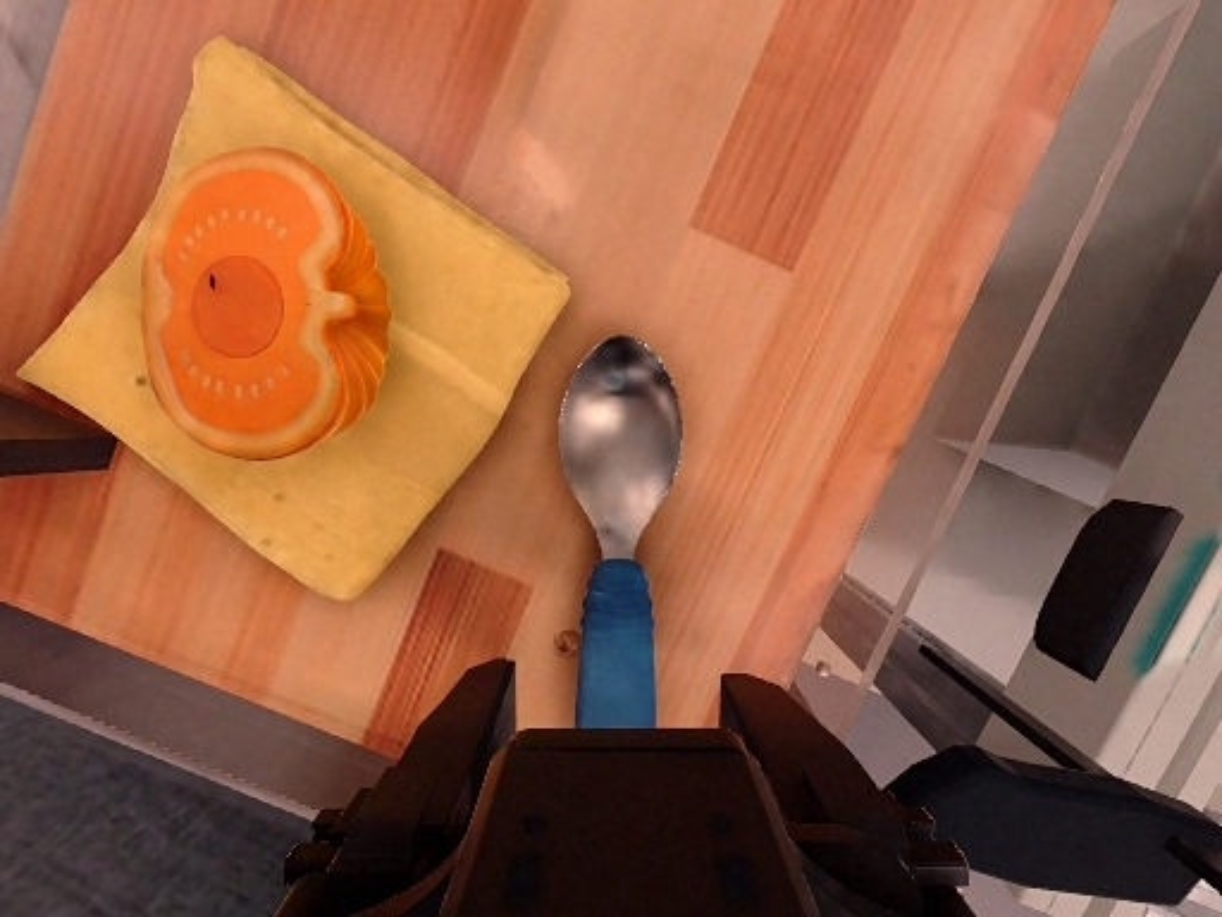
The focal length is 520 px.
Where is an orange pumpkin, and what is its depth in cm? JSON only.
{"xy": [232, 230], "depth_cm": 10.3}
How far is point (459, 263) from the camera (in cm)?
12.9
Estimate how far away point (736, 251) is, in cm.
13.7
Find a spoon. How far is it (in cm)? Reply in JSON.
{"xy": [621, 399], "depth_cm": 13.6}
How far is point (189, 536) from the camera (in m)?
0.145
